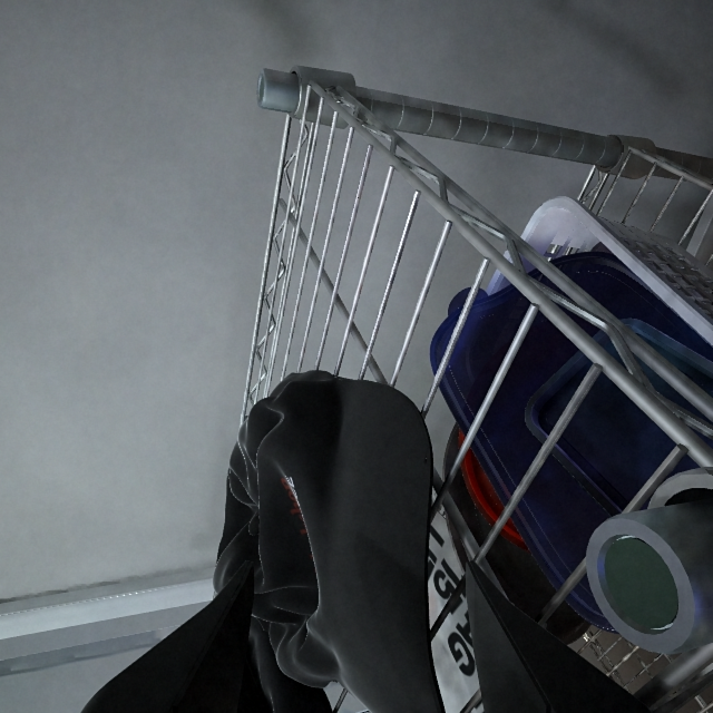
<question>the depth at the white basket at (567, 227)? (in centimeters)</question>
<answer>45.0</answer>
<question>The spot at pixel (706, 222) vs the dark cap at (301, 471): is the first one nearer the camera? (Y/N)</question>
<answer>N.</answer>
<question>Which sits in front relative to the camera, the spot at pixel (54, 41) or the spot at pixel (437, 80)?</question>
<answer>spot at pixel (54, 41)</answer>
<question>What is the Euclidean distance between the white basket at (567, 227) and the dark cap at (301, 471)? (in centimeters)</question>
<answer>31.9</answer>
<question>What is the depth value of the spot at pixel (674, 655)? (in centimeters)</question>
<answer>120.7</answer>
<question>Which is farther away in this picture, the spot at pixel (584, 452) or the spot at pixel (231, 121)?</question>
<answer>spot at pixel (231, 121)</answer>
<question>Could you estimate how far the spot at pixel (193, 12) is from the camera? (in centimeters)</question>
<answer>61.4</answer>
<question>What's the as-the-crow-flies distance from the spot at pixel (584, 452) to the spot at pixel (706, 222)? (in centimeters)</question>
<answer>89.9</answer>
